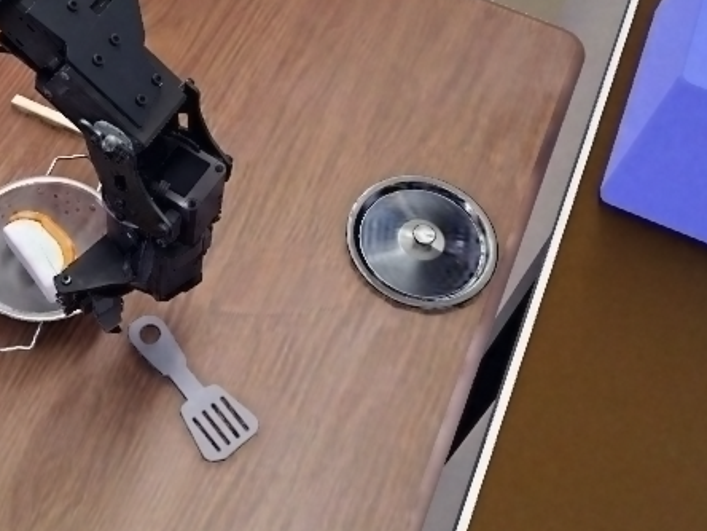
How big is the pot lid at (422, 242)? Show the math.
Actual size ≈ 9.9 cm
Edge pixels: (345, 242), (498, 242)
Size in pixels = 498 − 345 = 153 px
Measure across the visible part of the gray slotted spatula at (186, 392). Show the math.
Actual size ≈ 9.6 cm
Edge pixels: (127, 331), (239, 447)
Size in pixels = √((239 − 127)² + (447 − 331)²) = 161 px
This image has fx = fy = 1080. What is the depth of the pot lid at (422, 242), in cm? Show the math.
Distance from the camera = focal length × actual size / size in pixels = 1080 × 9.9 / 153 = 69.9 cm
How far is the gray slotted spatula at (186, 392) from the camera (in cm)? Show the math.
Distance from the camera = focal length × actual size / size in pixels = 1080 × 9.6 / 161 = 64.4 cm
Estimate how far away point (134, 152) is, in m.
0.44
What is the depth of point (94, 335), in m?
0.65
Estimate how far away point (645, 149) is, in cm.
55.6
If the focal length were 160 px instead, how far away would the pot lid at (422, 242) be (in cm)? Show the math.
Distance from the camera = focal length × actual size / size in pixels = 160 × 9.9 / 153 = 10.4 cm
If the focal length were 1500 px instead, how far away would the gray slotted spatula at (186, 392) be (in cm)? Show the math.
Distance from the camera = focal length × actual size / size in pixels = 1500 × 9.6 / 161 = 89.4 cm
